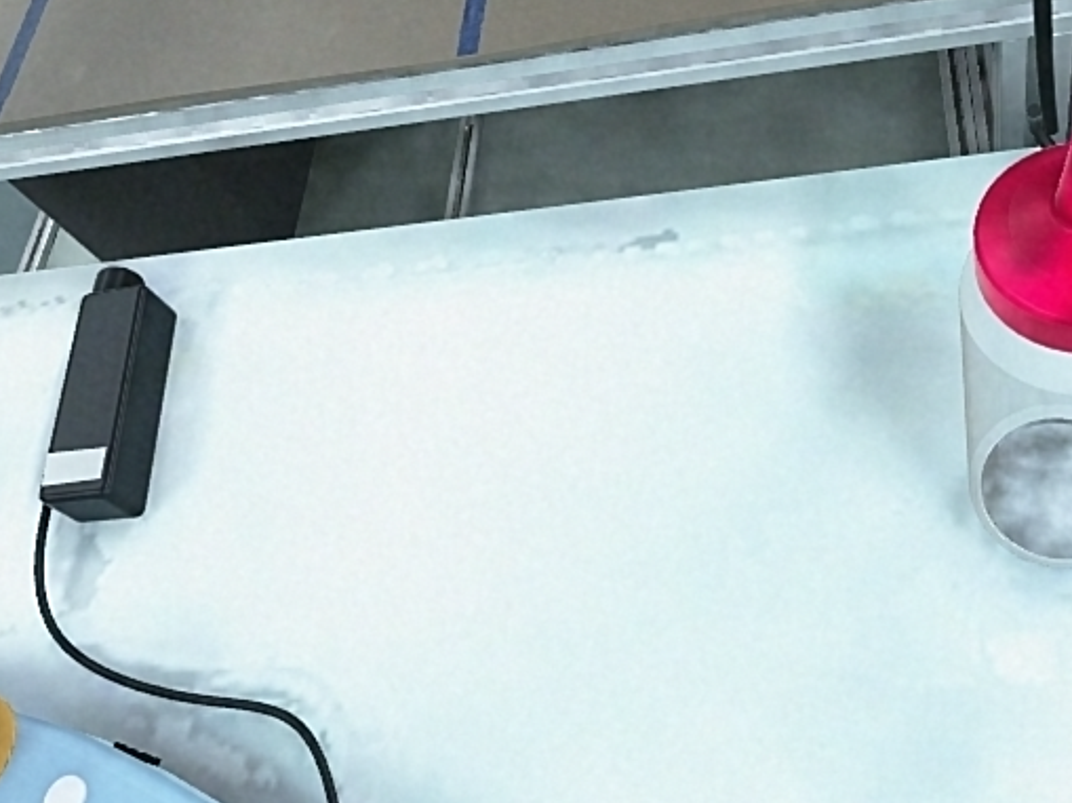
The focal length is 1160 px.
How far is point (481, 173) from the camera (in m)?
1.43
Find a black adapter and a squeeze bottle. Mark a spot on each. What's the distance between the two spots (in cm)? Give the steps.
Black adapter: pixel (112, 342), depth: about 52.7 cm
Squeeze bottle: pixel (1047, 479), depth: about 34.0 cm
Gap across the image: about 36.5 cm
Depth gap = 52.7 - 34.0 = 18.7 cm
Straight-line distance = sqrt(gap across the image^2 + depth gap^2) = sqrt(36.5^2 + 18.7^2) = 41.0 cm
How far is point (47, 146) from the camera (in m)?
0.58
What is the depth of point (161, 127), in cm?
54.9
